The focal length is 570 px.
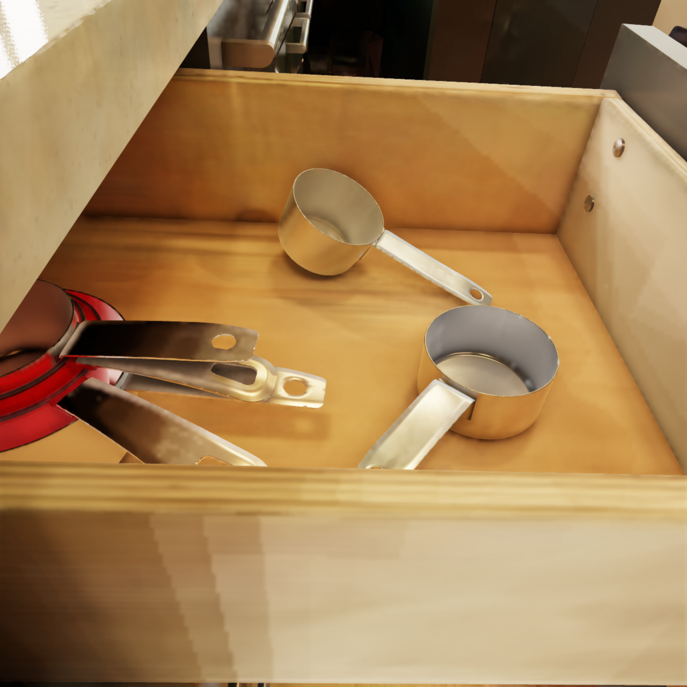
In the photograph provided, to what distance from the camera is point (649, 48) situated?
0.946ft

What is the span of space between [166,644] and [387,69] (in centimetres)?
201.7

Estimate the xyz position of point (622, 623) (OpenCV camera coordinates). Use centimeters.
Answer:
(7.6, 7.6, 15.4)

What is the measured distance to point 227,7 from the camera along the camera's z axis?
0.38 m

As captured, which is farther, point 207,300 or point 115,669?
point 207,300

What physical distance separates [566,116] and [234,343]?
0.22 metres

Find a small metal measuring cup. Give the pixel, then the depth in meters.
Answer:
(328,227), 0.336 meters

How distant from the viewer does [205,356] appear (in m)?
0.18

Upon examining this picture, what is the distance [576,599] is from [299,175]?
23.2 cm

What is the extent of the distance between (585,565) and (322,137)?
0.26 meters

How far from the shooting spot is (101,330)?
0.646ft

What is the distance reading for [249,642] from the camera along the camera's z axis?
16.0 cm

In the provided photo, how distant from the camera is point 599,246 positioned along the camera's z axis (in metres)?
0.31

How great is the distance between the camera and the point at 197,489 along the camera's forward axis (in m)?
0.12

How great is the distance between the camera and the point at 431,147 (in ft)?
1.07

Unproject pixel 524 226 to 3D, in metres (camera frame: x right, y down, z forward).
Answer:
(0.115, -0.075, 0.361)

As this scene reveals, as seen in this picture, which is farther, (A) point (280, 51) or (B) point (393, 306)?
(A) point (280, 51)

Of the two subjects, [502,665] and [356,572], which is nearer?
[356,572]
